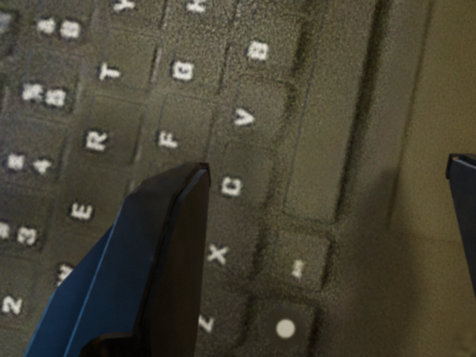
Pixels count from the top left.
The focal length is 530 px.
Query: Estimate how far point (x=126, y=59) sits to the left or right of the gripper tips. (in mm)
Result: left 51 millimetres
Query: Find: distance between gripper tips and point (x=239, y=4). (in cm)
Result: about 5.7 centimetres
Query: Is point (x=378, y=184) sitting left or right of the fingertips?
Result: right
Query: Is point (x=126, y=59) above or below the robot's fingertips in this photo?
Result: above
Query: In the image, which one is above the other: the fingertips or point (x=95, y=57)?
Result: point (x=95, y=57)
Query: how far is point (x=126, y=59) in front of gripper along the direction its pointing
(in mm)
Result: about 39 millimetres
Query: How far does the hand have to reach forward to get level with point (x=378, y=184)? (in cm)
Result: about 2.3 centimetres
